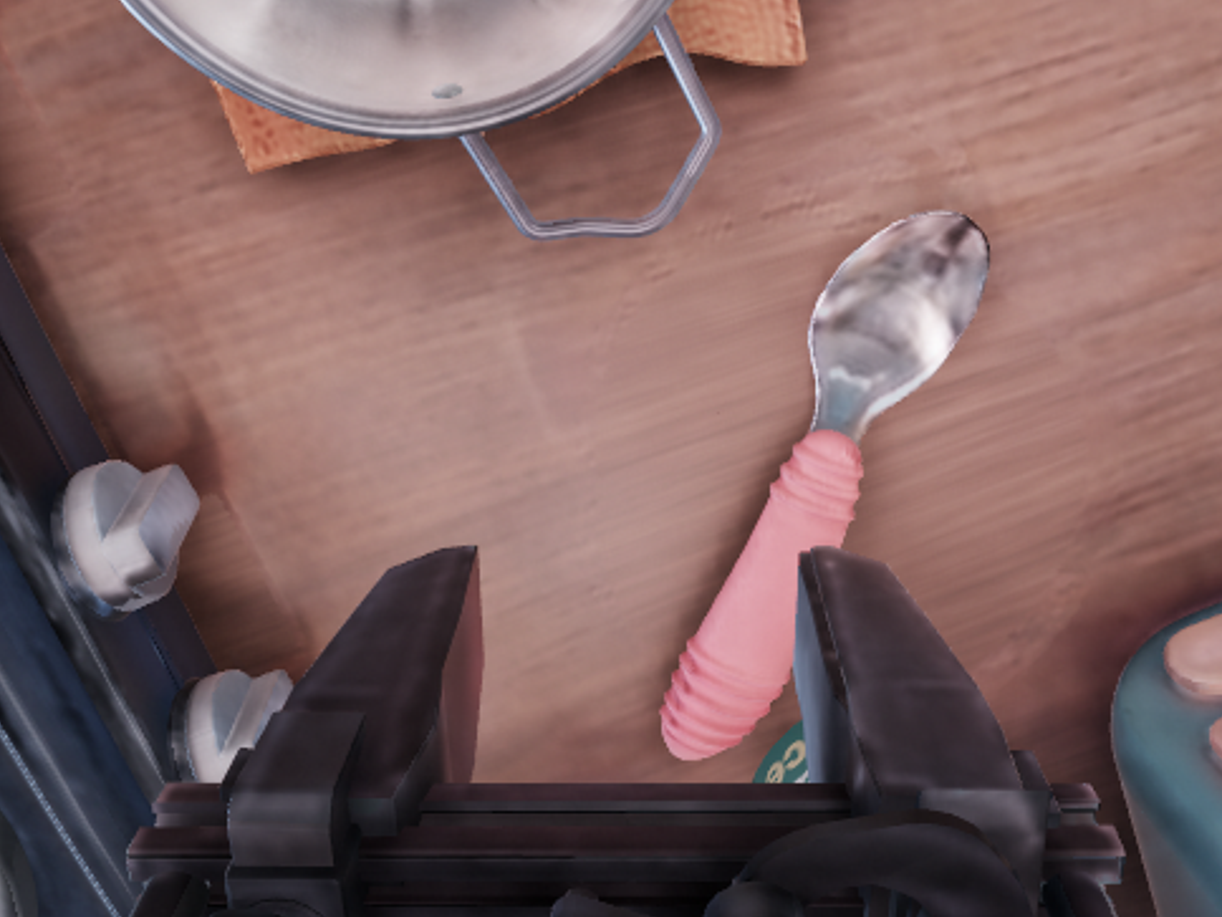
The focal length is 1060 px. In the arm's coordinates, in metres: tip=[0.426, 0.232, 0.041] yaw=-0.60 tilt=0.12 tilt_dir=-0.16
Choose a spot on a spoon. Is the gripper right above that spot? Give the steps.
Spoon: pixel (867, 309)
Spot straight below the gripper: (599, 428)
Offset right in the image ≈ 0.055 m
Offset up in the image ≈ 0.024 m
Image right, in the arm's axes = (cos(yaw), sin(yaw)) = (cos(-0.60), sin(-0.60)) = (0.825, -0.565)
Image up, in the arm's axes = (-sin(yaw), cos(yaw)) = (0.565, 0.825)
Move = offset right × image right + offset up × image up = 0.055 × (0.825, -0.565) + 0.024 × (0.565, 0.825) = (0.059, -0.011) m
New position = tip + move = (0.426, 0.232) + (0.059, -0.011) = (0.485, 0.221) m
Distance to move = √(0.059² + (-0.011)²) = 0.060 m
Lined up (within 0.02 m)? 0.060 ≥ 0.02, so no
